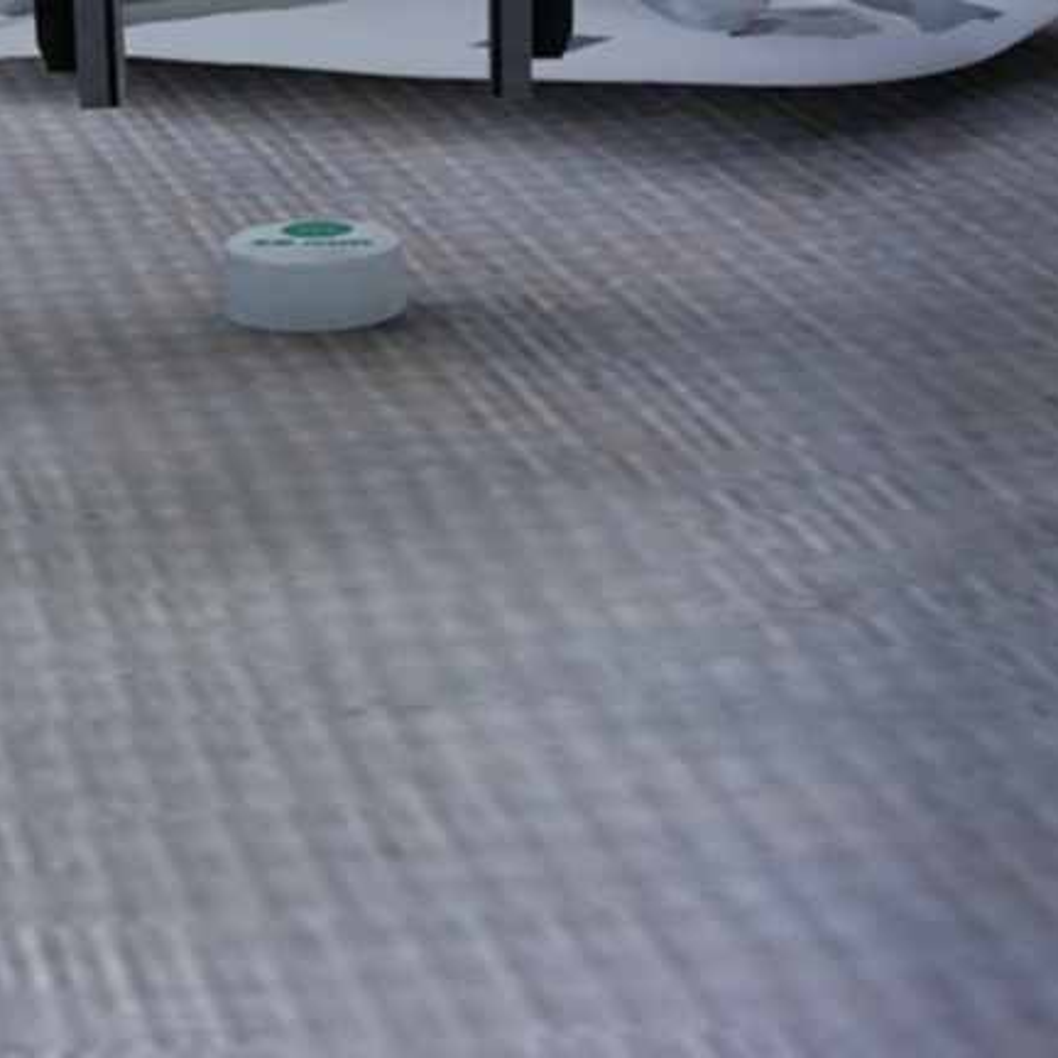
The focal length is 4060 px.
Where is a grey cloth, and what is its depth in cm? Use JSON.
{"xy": [689, 13], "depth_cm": 78.5}
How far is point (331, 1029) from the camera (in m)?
0.41
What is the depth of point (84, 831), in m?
0.47
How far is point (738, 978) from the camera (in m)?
0.42
